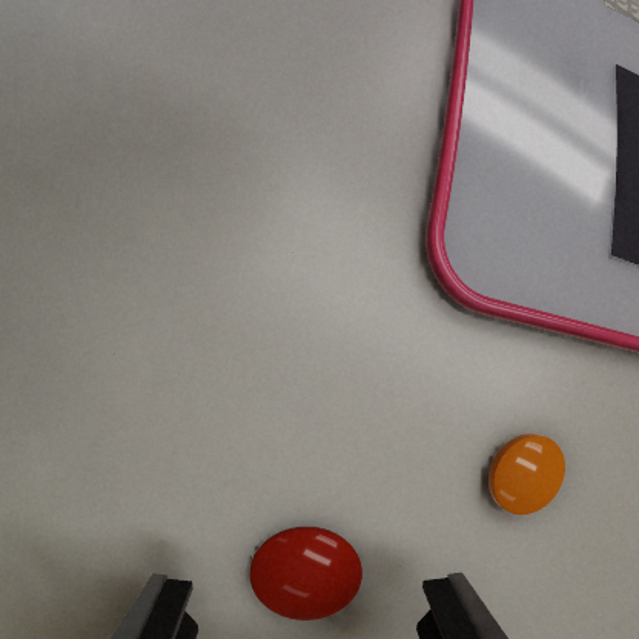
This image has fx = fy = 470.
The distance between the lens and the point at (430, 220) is 6.0 inches.
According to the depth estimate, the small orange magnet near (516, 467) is 5.8 inches from the camera.
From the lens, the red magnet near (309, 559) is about 5.7 inches away.
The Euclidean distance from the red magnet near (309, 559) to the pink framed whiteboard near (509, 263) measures 4.8 inches.
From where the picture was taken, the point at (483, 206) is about 6.1 inches away.
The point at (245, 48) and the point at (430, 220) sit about 3.9 inches from each other.
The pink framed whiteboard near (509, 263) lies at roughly 6.0 inches from the camera.
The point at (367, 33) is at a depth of 6.5 inches.
